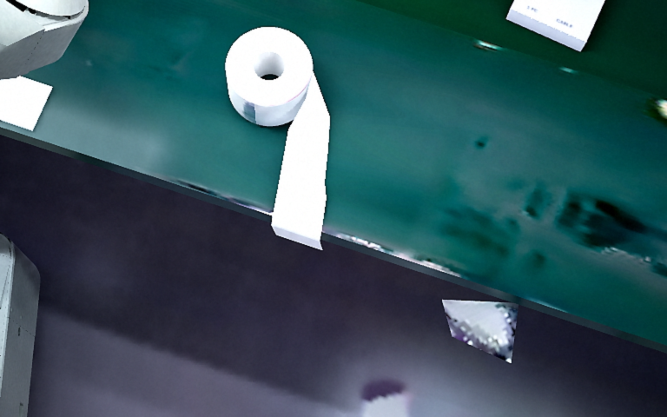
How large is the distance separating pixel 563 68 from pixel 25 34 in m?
0.736

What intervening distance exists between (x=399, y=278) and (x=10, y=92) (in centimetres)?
93.3

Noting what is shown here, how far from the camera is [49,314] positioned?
1.973 meters

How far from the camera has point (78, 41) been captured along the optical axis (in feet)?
4.420

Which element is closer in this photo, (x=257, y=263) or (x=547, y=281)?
(x=547, y=281)

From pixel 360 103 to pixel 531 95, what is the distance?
0.737ft

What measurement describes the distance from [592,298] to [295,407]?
2.680 ft

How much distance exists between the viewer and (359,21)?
54.04 inches

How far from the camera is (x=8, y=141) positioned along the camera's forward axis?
2073 millimetres

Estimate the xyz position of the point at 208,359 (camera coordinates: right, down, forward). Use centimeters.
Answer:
(-23.7, 28.7, 195.9)

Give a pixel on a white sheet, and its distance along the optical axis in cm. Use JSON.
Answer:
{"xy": [25, 107], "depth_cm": 131.3}

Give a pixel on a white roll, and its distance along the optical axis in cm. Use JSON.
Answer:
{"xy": [286, 103], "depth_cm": 126.3}

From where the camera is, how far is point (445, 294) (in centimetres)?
201.5

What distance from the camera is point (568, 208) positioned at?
4.286 feet

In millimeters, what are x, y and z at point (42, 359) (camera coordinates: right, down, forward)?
(-550, 285, 1947)

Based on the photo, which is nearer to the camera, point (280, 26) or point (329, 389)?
point (280, 26)

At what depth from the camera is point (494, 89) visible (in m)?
1.351

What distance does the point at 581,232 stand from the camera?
1.298 m

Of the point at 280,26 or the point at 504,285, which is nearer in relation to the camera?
the point at 504,285
